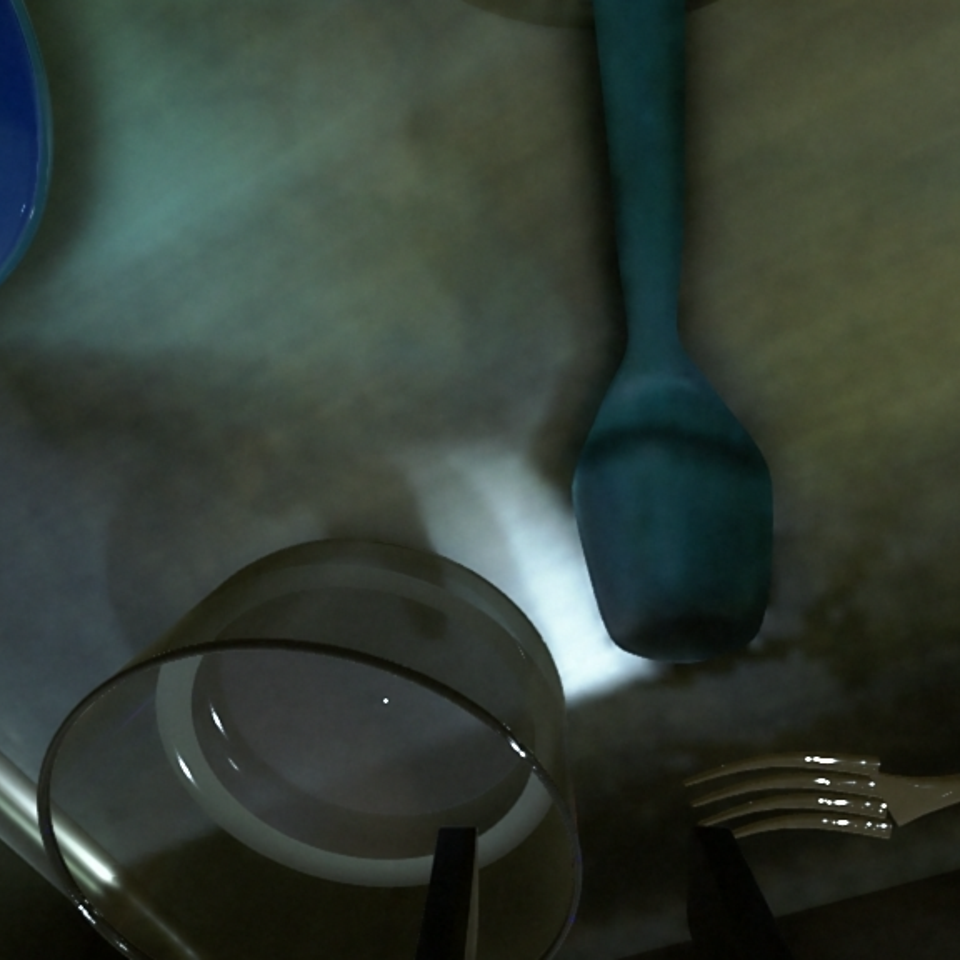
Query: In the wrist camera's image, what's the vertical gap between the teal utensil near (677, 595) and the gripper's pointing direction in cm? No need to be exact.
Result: 4 centimetres up
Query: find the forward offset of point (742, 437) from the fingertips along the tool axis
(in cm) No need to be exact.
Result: 2 centimetres
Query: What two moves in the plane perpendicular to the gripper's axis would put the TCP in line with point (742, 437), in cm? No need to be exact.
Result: 3 centimetres right, 8 centimetres up
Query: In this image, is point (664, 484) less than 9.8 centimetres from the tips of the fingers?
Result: yes
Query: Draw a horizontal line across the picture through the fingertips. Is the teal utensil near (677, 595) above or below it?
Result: above
